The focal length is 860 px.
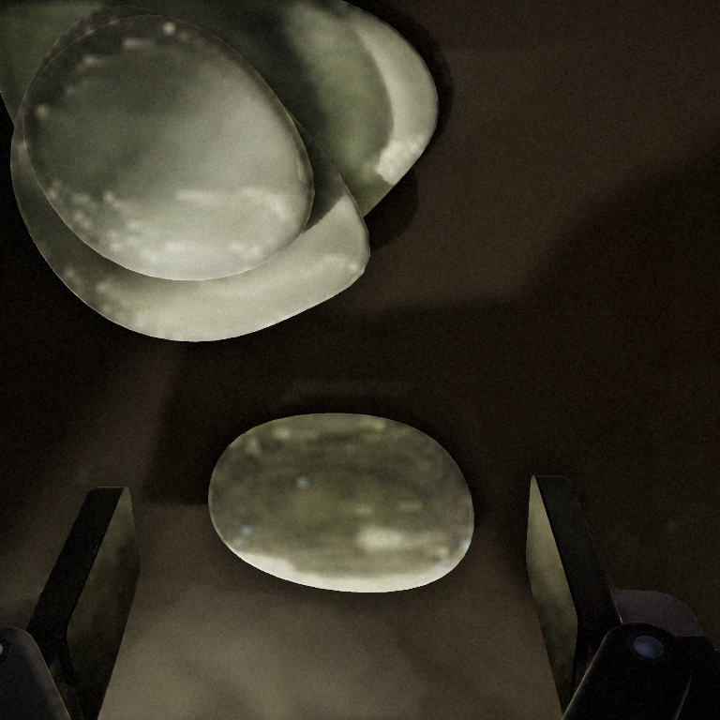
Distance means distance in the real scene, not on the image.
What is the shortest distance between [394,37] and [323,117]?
0.025 metres

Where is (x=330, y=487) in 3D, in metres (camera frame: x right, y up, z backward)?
(-0.006, -0.025, -0.168)

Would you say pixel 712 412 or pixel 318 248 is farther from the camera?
pixel 712 412

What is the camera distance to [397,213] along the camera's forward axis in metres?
0.192

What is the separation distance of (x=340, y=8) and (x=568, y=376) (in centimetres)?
9.4

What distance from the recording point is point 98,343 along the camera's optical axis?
187mm

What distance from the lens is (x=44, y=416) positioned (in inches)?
7.29

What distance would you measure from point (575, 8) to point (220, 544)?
0.145 m

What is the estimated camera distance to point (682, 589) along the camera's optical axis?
0.593 ft

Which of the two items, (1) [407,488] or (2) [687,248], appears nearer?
(1) [407,488]

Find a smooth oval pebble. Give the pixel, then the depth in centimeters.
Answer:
[372,507], 16.7 centimeters

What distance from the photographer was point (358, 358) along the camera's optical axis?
18.7 centimetres

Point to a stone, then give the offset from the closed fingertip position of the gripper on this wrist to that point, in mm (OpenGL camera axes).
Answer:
(185, 197), offset (-24, 54, 25)

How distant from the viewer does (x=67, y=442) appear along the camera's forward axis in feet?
0.605

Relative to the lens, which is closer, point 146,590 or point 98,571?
point 98,571

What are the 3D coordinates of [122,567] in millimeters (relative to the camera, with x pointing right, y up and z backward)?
(-42, -37, -152)

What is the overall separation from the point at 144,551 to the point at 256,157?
8.8cm

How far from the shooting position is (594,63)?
197 millimetres

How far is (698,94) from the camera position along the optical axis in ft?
0.642
